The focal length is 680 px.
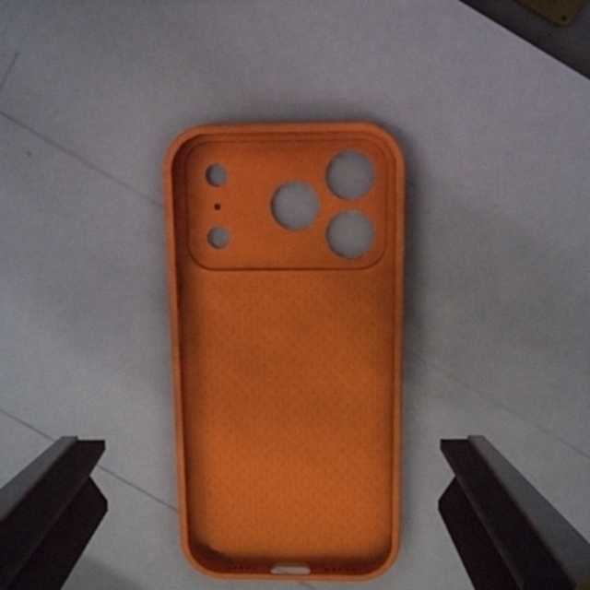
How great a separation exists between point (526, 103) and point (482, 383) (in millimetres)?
93

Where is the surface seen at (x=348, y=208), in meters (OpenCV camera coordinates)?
(0.017, -0.028, 0.221)

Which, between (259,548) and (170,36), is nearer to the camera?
(170,36)

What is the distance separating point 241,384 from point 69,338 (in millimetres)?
62

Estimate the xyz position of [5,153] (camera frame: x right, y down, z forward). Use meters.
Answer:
(-0.097, -0.047, 0.227)

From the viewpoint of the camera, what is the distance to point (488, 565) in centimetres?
14.4

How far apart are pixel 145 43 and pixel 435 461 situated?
0.170 meters

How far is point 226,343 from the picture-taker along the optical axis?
22.8 centimetres

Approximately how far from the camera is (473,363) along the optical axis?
0.751 feet

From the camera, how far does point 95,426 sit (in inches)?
9.42

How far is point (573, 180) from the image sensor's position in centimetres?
21.8

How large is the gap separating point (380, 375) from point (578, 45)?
2.278 feet

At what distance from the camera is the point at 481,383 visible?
0.754 feet

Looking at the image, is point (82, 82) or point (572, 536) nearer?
point (572, 536)

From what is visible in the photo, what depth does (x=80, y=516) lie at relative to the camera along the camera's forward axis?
0.166 meters

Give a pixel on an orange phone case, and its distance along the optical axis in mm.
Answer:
(284, 361), 228 mm

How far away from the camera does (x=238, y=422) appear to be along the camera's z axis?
0.764 ft

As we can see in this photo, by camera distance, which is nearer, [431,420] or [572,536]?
[572,536]
